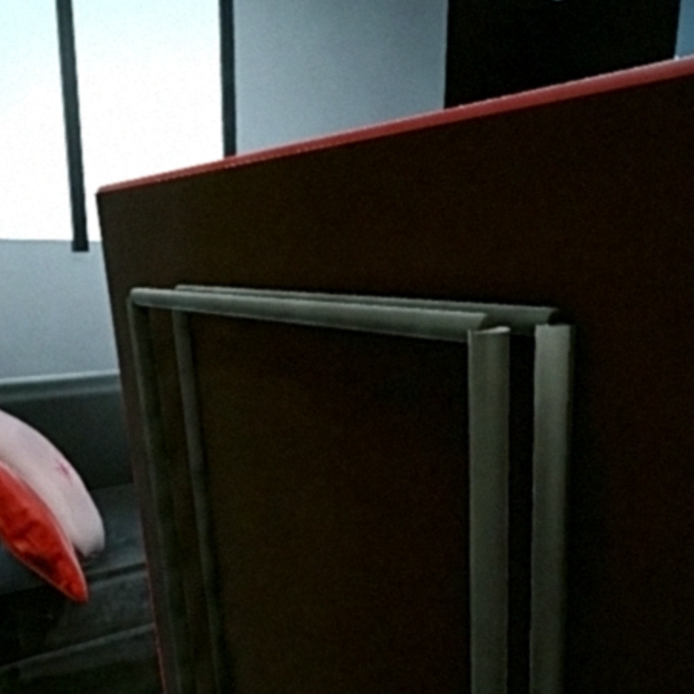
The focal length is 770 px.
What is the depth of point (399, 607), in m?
0.597
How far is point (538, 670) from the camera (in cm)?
47.0
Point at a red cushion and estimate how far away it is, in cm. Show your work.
Position in the image: (37, 535)
Edges: (1, 542), (46, 503)
Apparent size = √((46 - 1)² + (542 - 503)²) = 60 px
Real size ≈ 11.6 cm
Depth = focal length · real size / apparent size = 770 · 11.6 / 60 = 148.9 cm
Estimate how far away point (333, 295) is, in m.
0.571
